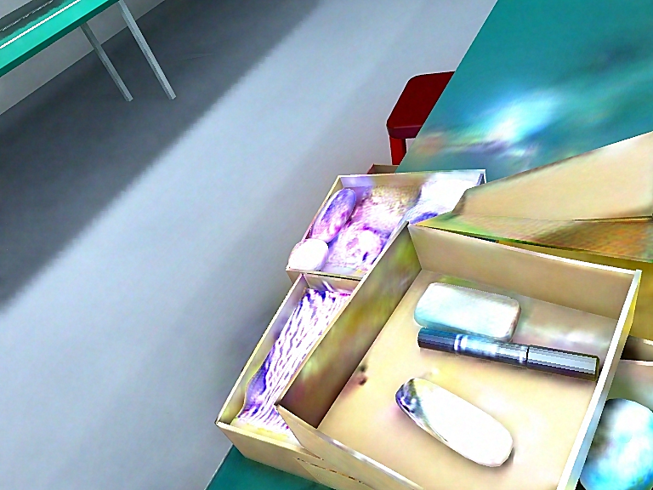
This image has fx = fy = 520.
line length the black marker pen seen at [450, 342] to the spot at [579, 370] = 97 mm
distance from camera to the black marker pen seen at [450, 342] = 427 mm
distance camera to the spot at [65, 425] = 1613 mm
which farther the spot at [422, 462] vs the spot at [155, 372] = the spot at [155, 372]
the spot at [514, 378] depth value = 404 mm
